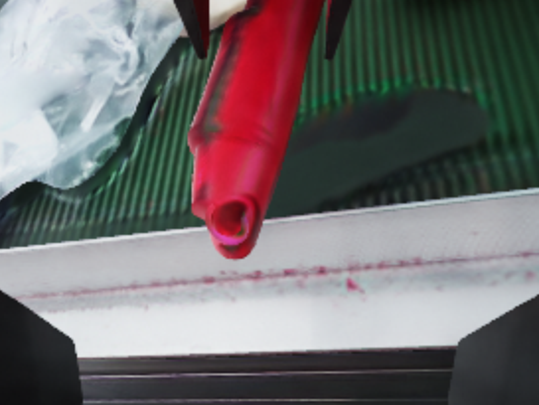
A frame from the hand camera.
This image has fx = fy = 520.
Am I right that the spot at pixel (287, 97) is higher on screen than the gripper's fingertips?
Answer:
Yes.
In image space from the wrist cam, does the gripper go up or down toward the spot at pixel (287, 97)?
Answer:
Up in the wrist-cam view.
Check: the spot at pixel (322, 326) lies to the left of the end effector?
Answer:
No
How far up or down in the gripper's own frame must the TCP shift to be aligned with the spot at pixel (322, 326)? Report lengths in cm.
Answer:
Move 5.9 cm down.
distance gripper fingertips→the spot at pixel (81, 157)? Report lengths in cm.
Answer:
About 26.0 cm.
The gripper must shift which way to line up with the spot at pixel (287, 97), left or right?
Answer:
The spot at pixel (287, 97)? right.
